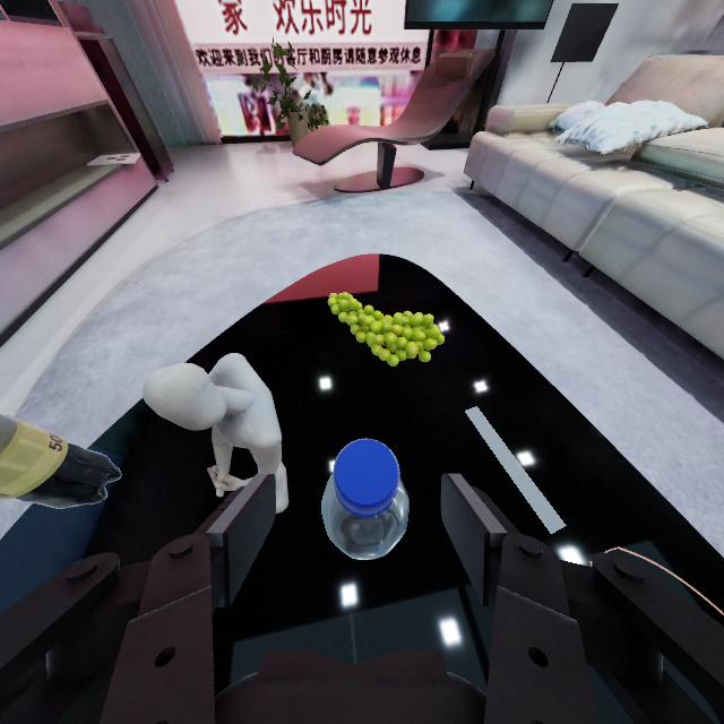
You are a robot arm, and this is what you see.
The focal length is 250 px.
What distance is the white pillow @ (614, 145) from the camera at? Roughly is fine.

121 centimetres

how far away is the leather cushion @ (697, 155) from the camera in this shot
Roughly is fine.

106 centimetres

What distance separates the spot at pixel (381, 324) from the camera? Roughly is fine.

46 centimetres

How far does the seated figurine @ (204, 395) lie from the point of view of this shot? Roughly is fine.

17 centimetres

